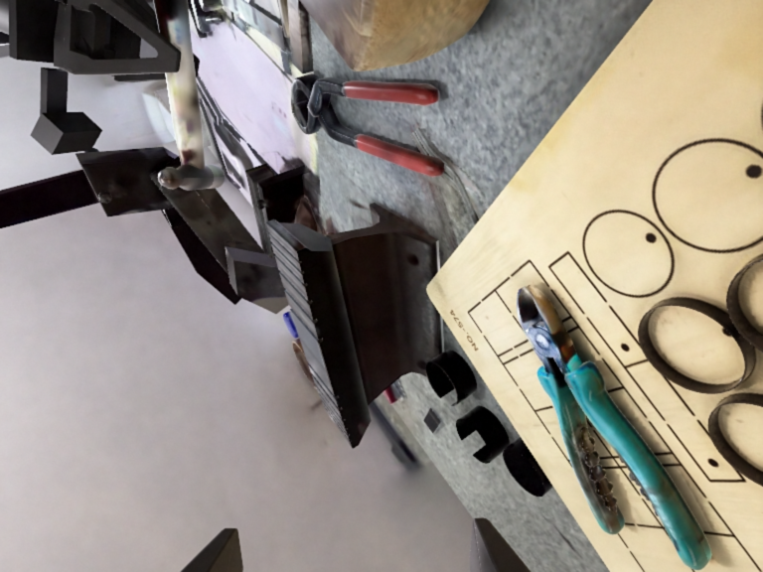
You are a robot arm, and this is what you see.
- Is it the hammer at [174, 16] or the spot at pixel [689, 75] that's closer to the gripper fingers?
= spot at pixel [689, 75]
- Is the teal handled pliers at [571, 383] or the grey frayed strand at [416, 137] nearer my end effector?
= teal handled pliers
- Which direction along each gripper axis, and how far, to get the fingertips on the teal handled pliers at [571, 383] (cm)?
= right by 11.1, down by 4.4, forward by 13.8
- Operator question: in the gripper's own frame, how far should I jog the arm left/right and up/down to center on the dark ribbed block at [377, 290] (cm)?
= right by 0.2, down by 5.1
